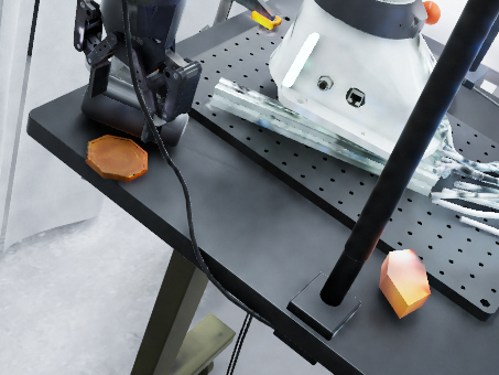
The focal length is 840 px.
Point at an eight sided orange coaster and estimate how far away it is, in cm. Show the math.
Position in the image: (133, 160)
Edges: (87, 152), (147, 164)
Size in the image = √((147 - 87)² + (164 - 152)²) = 61 px
True size ≈ 6.4 cm
Distance = focal length × true size / size in the image = 840 × 6.4 / 61 = 88.1 cm
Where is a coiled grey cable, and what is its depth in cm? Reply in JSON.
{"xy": [473, 168], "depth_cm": 98.6}
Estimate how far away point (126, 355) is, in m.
1.744
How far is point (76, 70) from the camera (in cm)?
162.7
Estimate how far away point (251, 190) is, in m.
0.902
